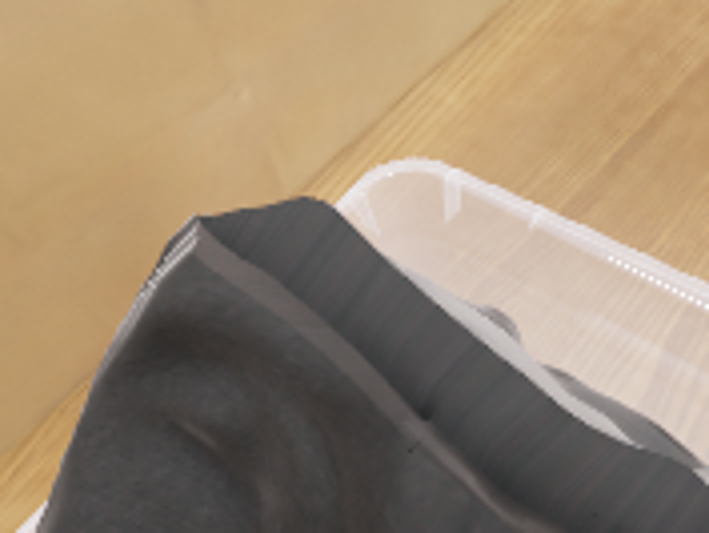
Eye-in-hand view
**Of the spot at (70, 366) and the spot at (306, 438), which sits deeper in the scene?**
The spot at (70, 366)

**Of the spot at (474, 390) and the spot at (26, 6), which sits deeper in the scene?**
The spot at (26, 6)

**Of the spot at (2, 202) and the spot at (686, 258), which sits deeper in the scene?**
The spot at (686, 258)

**i need the depth for the spot at (490, 142)**
443 millimetres

**What is the direct line distance between the spot at (2, 202) and the spot at (70, 366)?**
125 millimetres

**What distance separates the spot at (26, 6) from the spot at (490, 142)?**
298 millimetres

